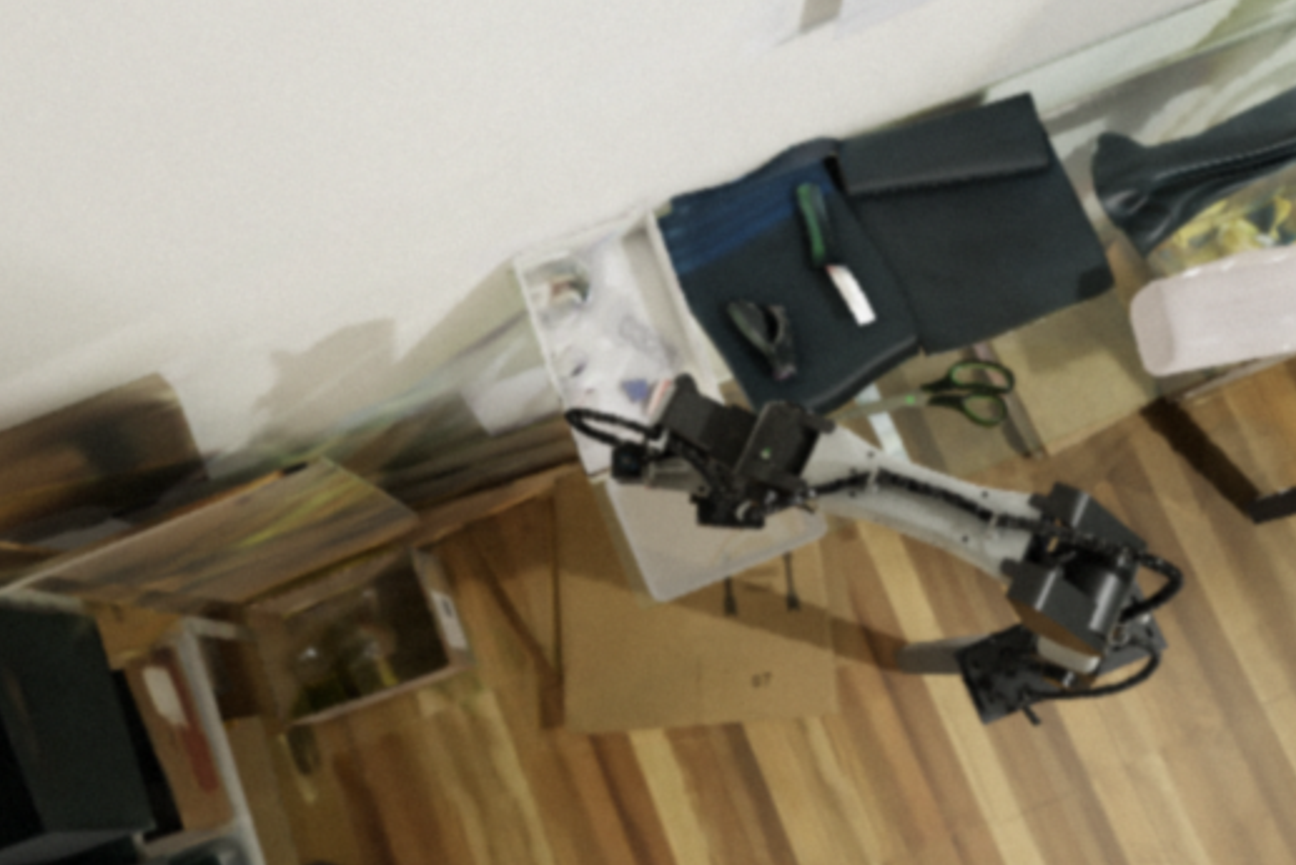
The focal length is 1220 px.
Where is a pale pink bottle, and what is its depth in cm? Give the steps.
Pixel: (1176, 329)
Edges: (1248, 250), (1267, 355)
Span in pixels = √((1267 − 1248)² + (355 − 250)²) = 107 px
True span ≈ 10.9 cm
Distance = focal length × true span ÷ span in pixels = 1220 × 10.9 ÷ 107 = 124.3 cm
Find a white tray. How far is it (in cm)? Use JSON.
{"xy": [617, 267], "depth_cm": 136.2}
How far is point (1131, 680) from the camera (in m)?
1.08
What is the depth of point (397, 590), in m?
2.17
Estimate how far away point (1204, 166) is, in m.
1.35
